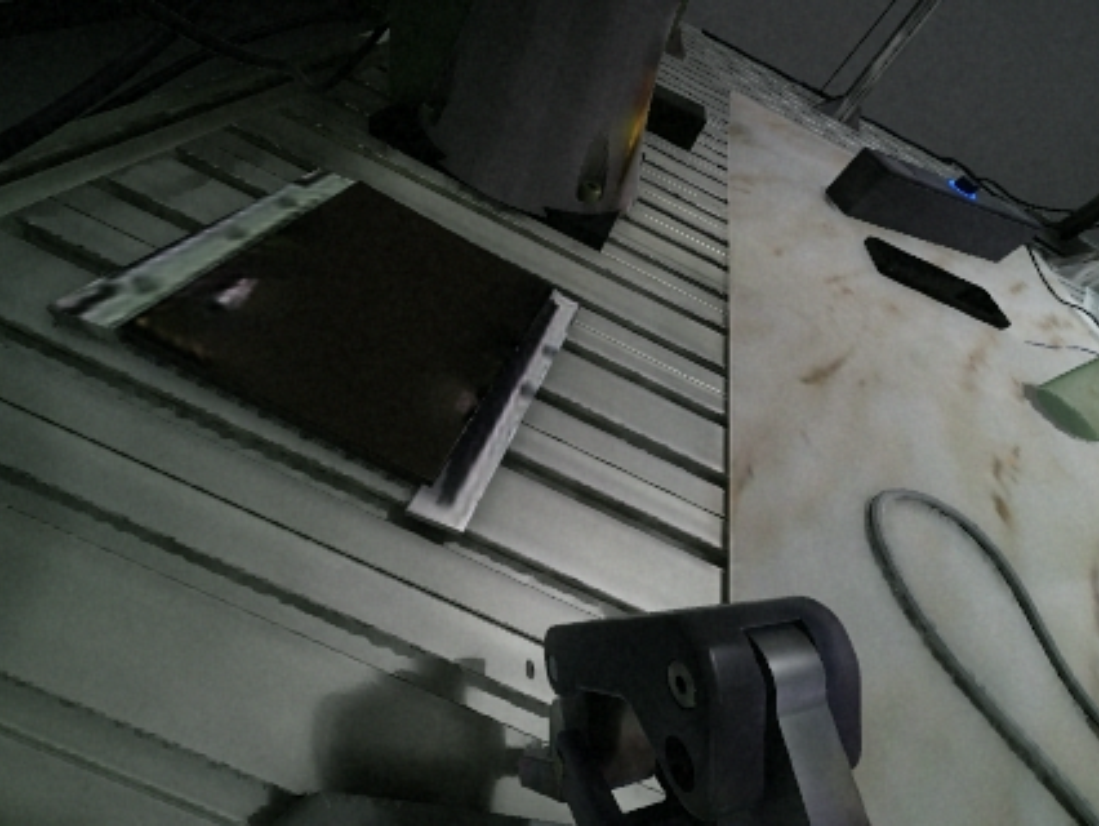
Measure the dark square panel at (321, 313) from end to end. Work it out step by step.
Real size ~ 18.1 cm
Opposite edges: (184, 237), (520, 423)
Size in pixels = sqrt((520 - 184)**2 + (423 - 237)**2) = 384 px
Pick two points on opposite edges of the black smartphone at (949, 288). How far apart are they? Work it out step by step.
Real size ~ 17.7 cm
Opposite edges: (866, 250), (1005, 315)
Size in pixels = sqrt((1005 - 866)**2 + (315 - 250)**2) = 153 px
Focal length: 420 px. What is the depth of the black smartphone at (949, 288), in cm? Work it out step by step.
Depth = focal length * real size / size in pixels = 420 * 17.7 / 153 = 48.6 cm
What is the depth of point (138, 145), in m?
0.239
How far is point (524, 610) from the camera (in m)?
0.165
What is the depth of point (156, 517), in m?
0.146
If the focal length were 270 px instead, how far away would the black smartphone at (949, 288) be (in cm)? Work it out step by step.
Depth = focal length * real size / size in pixels = 270 * 17.7 / 153 = 31.2 cm
